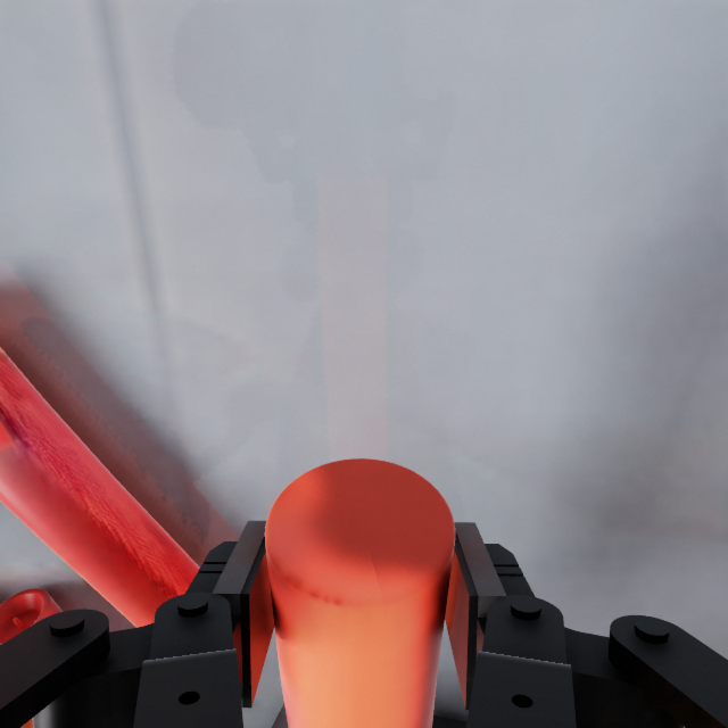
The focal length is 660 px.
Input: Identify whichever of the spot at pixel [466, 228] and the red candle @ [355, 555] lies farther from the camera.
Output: the spot at pixel [466, 228]
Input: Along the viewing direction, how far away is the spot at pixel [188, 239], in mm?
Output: 235 millimetres
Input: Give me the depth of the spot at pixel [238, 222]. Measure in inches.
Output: 9.1 inches
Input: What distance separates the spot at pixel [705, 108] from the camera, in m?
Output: 0.215 metres
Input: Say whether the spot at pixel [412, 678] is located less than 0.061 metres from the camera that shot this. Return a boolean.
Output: false
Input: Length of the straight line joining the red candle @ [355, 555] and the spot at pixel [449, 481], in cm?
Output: 17.8 centimetres
